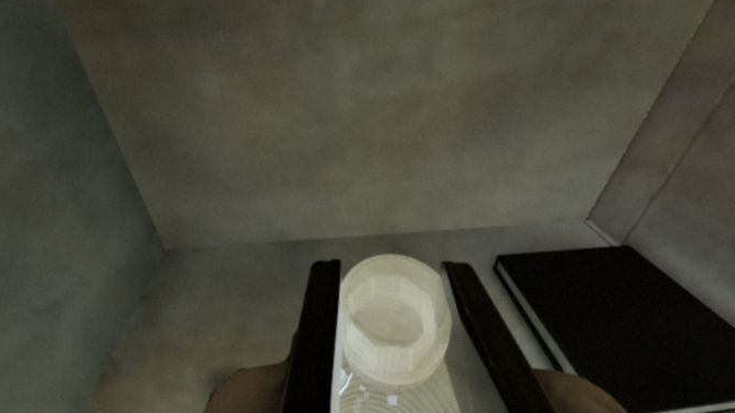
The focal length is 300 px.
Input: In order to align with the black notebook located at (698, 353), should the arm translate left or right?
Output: right
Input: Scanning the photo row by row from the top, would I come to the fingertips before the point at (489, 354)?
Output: yes
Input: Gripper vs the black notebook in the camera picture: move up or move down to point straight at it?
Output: down
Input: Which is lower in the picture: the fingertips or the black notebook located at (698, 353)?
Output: the black notebook located at (698, 353)
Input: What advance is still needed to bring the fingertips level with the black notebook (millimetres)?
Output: 108 millimetres
